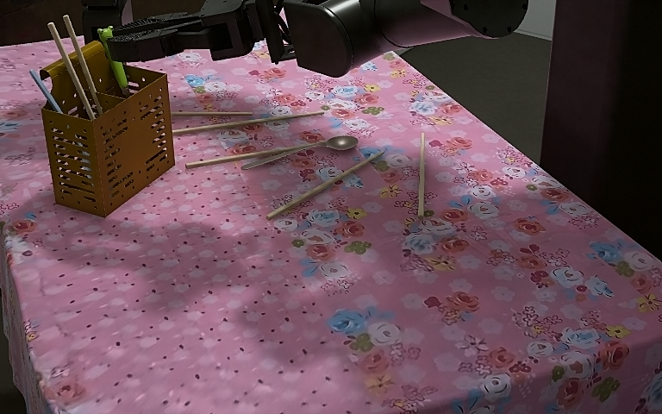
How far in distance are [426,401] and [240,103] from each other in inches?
27.41

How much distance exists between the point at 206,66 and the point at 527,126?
1.646 meters

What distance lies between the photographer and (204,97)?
1.604m

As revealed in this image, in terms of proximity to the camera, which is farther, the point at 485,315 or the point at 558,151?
the point at 558,151

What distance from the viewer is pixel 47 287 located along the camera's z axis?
1.183 meters

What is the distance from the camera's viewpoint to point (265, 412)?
3.304 ft

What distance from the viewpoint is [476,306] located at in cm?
114.9

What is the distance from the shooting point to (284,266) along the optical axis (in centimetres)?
121.6

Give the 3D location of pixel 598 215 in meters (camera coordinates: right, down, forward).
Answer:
(0.323, 0.010, 1.306)

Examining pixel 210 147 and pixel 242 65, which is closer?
pixel 210 147

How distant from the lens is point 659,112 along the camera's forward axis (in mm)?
1417

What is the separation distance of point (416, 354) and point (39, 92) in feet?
2.679

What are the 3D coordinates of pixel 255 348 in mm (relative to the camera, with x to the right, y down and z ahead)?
(-76, 143, 1089)

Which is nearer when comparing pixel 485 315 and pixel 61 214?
pixel 485 315

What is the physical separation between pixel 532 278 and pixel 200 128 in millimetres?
542

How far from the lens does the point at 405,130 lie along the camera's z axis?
1.507 m

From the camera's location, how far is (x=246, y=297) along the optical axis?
1.165 metres
